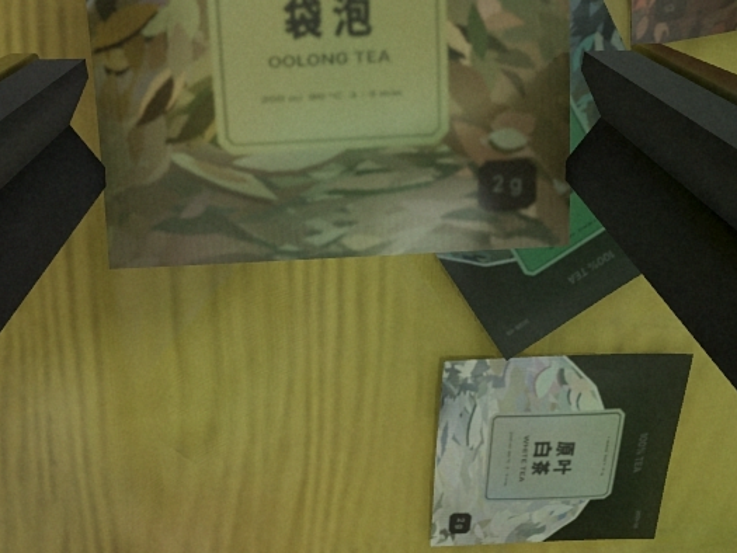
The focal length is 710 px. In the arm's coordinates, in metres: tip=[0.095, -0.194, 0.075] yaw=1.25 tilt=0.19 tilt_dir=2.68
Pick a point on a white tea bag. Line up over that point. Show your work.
White tea bag: pixel (548, 432)
Spot straight below the gripper: (322, 80)
Gap right in the picture ≈ 0.080 m
Gap up in the picture ≈ -0.119 m
Picture right, in the arm's axes = (cos(yaw), sin(yaw)) = (cos(1.25), sin(1.25)) = (0.315, 0.949)
Picture up, in the arm's axes = (-sin(yaw), cos(yaw)) = (-0.949, 0.315)
Move = gap right · picture right + gap up · picture up = 0.080 · (0.315, 0.949) + (-0.119) · (-0.949, 0.315) = (0.138, 0.038) m
Goal = tip + move = (0.095, -0.194) + (0.138, 0.038) = (0.233, -0.156) m
Length of the move = √(0.138² + 0.038²) = 0.143 m
Lined up before the move (within 0.02 m)? 0.143 ≥ 0.02, so no
